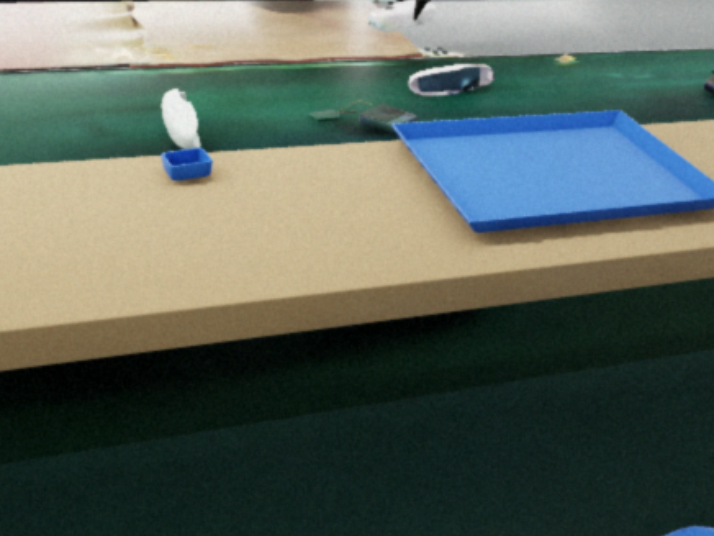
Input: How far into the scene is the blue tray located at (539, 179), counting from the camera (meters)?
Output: 1.13 meters
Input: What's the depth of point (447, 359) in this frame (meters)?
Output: 1.95 meters
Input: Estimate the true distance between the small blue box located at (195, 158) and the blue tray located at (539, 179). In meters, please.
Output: 0.41 meters
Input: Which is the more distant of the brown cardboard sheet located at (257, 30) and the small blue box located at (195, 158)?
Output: the brown cardboard sheet
